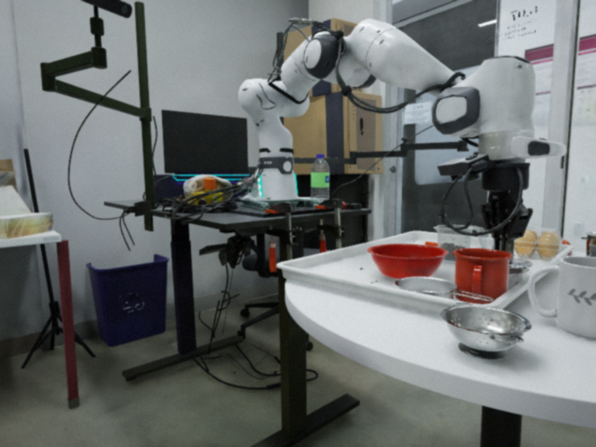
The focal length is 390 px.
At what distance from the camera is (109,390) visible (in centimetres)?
173.9

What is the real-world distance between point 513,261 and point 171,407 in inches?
57.23

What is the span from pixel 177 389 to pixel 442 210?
1.539 metres

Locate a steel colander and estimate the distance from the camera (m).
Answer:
(500,337), 0.440 m

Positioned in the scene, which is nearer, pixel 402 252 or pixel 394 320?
pixel 394 320

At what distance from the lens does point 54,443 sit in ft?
4.585

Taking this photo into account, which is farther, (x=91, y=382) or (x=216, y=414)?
(x=91, y=382)

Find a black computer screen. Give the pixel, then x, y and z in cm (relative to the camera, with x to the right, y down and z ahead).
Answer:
(227, 152), at (-30.7, -31.0, 171.1)

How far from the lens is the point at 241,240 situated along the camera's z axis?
1.202 m

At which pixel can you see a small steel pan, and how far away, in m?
[445,288], 0.686 m

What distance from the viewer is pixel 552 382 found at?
1.347ft

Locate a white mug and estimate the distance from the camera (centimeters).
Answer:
(579, 323), 51.7 centimeters

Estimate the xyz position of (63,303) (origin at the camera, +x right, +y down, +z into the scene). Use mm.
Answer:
(-932, 316, 1556)

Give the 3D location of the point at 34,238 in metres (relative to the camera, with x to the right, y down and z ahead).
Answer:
(-0.982, 0.056, 1.460)

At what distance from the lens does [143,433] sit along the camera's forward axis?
4.749 ft

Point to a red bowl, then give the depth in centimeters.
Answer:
(417, 260), 75.0 centimeters

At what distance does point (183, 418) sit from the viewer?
60.35 inches

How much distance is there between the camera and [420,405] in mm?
1603

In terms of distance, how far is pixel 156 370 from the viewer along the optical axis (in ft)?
6.050

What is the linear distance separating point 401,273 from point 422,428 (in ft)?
3.248

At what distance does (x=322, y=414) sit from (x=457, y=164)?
1.137 m

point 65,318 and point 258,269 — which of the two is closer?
point 65,318

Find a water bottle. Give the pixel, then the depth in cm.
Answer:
(322, 190), 142.0 cm
